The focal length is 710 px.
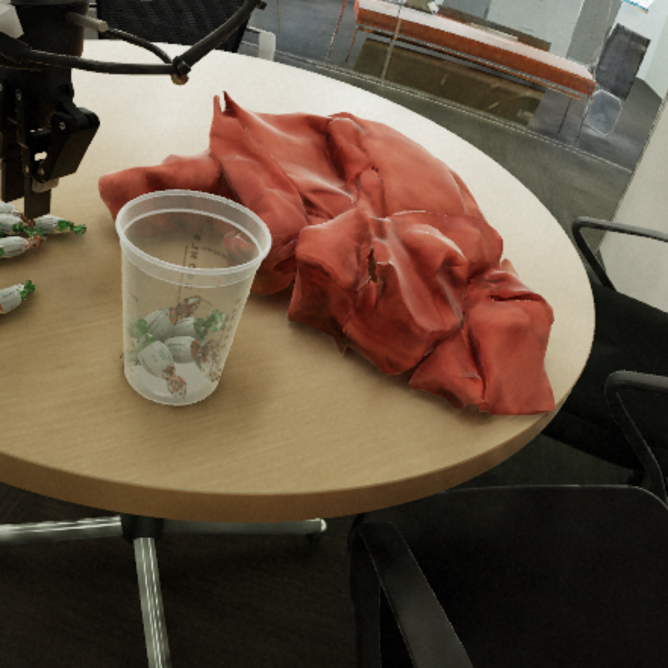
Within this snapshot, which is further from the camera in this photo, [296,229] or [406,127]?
[406,127]

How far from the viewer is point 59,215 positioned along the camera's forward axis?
0.59 meters

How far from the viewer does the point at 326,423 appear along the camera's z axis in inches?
18.74

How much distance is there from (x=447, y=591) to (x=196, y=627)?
0.58m

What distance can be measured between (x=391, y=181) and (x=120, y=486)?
1.162 feet

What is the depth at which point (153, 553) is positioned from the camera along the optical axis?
1090mm

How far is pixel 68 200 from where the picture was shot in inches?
24.30

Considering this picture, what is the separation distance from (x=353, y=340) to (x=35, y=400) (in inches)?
9.13

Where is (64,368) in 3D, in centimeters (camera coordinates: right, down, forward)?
(-17.9, 2.3, 44.9)

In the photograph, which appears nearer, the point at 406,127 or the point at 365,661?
the point at 365,661

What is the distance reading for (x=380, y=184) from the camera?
2.037ft

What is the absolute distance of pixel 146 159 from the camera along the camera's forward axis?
2.357 ft

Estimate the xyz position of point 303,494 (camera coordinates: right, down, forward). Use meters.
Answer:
(-0.017, 0.097, 0.423)

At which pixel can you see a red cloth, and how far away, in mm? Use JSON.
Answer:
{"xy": [332, 176], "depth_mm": 661}

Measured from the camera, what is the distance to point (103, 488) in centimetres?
39.3

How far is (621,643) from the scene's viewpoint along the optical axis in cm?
67.5

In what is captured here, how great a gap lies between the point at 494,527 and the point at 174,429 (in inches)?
18.37

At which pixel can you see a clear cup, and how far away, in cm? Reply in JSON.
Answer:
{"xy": [179, 259], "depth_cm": 46.2}

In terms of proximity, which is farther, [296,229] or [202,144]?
[202,144]
